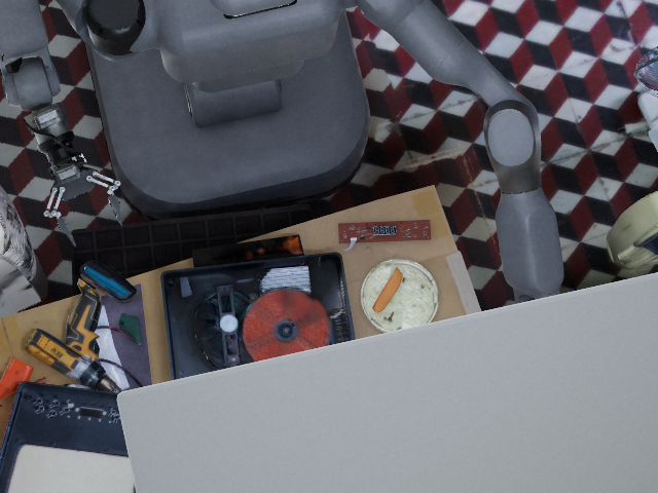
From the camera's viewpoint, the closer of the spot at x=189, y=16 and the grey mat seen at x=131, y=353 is the spot at x=189, y=16.
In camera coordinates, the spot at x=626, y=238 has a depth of 380 cm.
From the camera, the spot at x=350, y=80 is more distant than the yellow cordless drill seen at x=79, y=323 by 53 cm.
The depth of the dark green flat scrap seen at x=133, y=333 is 333 cm.
